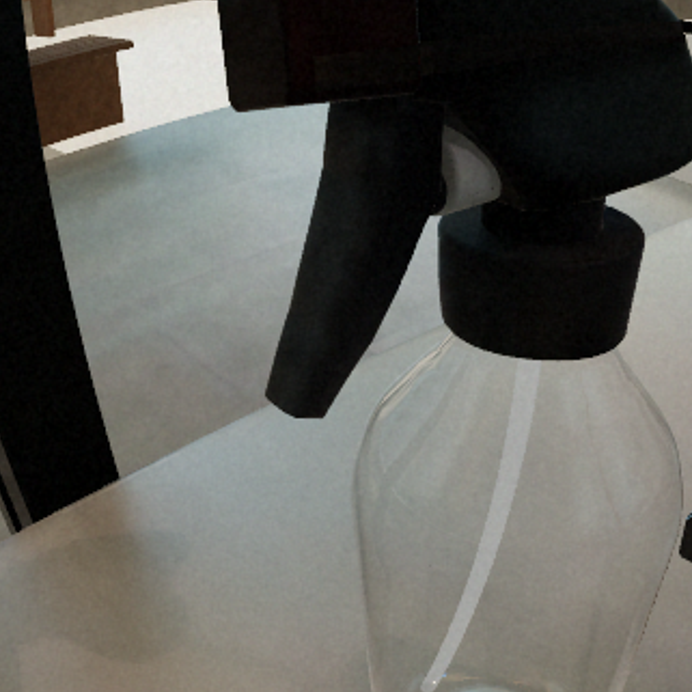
Query: depth from camera for pixel <445, 113>
A rough figure will do.
Result: The camera is separated from pixel <445, 113> by 0.09 m.
Query: What's the z-distance of pixel <343, 514> from the camera? A rough figure will do.
Result: Relative to the camera, pixel <343, 514> sits at a depth of 0.28 m.
Query: How far is pixel <466, 236> to pixel <333, 151>? A rough figure will do.
Result: The real-world distance between pixel <466, 236> and pixel <333, 151> is approximately 0.03 m.
